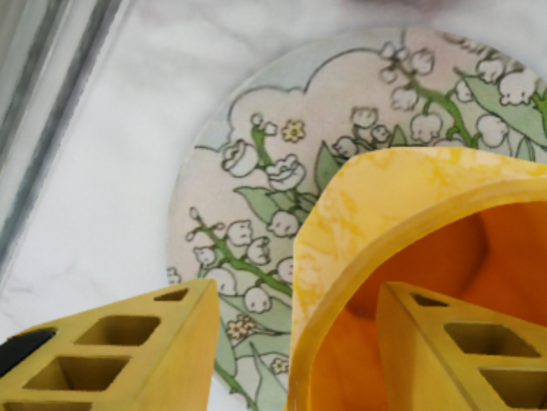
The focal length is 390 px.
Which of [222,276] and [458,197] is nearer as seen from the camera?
[458,197]

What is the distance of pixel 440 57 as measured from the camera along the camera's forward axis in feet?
0.473

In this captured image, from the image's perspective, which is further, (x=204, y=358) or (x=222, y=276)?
(x=222, y=276)

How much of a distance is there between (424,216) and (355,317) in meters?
0.109

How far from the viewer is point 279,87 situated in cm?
15.0

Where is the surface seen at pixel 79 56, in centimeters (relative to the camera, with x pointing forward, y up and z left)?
(18.0, 6.9, 8.9)

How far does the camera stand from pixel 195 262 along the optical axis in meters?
0.168

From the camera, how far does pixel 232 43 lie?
0.493 feet

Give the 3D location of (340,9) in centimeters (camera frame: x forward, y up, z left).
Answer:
(14.5, 7.4, -2.5)

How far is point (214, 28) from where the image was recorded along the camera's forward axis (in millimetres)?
149

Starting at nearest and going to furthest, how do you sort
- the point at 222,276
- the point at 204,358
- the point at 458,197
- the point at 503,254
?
the point at 458,197
the point at 204,358
the point at 503,254
the point at 222,276

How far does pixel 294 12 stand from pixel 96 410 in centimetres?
14.2

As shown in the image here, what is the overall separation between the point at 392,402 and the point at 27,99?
0.227 m

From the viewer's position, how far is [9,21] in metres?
0.195

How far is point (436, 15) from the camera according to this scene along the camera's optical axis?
14.3 cm

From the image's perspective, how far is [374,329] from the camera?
15.4 centimetres

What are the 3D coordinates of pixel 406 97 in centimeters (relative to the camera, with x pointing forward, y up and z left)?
(14.8, 4.1, -5.1)

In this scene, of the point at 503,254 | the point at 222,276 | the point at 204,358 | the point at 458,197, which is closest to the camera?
the point at 458,197

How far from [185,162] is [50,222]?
6.7 centimetres

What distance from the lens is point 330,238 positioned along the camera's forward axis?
8.2 centimetres

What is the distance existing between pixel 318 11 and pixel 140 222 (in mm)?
112

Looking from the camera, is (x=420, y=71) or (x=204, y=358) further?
(x=420, y=71)

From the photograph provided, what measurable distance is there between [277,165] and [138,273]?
78 mm
